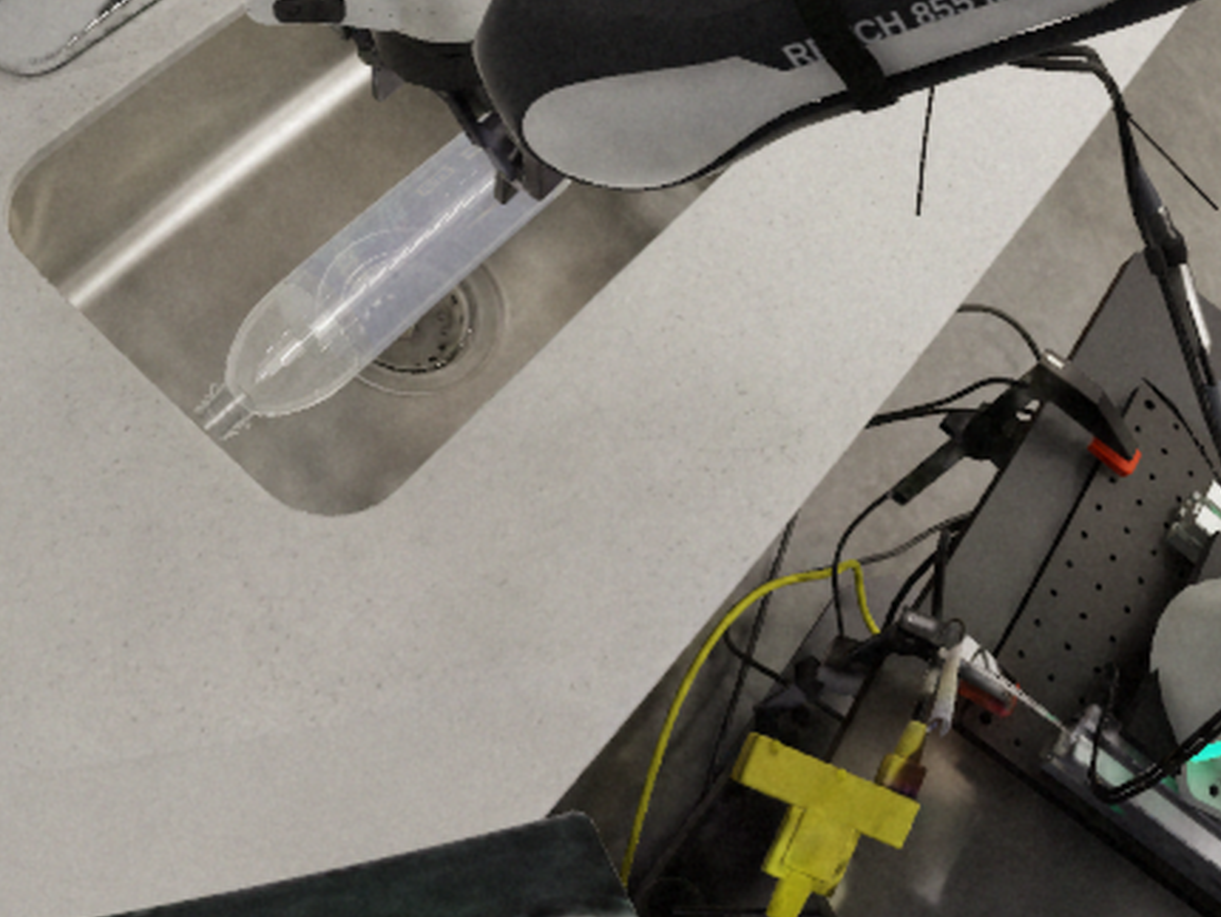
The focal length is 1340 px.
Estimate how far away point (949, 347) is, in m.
1.83
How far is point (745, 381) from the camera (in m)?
0.70
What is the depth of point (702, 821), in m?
1.39
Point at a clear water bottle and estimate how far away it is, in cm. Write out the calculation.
Location: (336, 296)
Endpoints: (329, 239), (408, 328)
Apparent size = √((408 − 329)² + (328 − 239)²) = 119 px
Physical size ≈ 7.1 cm
Depth = focal length × physical size / apparent size = 1340 × 7.1 / 119 = 79.9 cm
